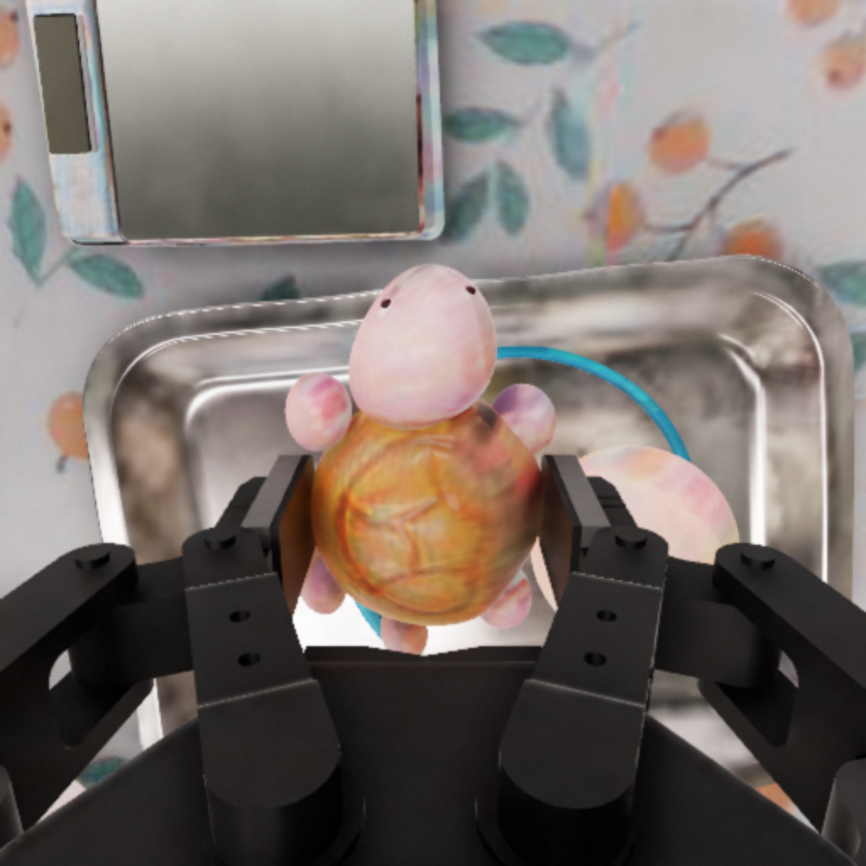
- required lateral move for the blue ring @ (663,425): right
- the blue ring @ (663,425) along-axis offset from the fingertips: 3.7in
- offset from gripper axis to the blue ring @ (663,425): right 3.2in / down 0.6in
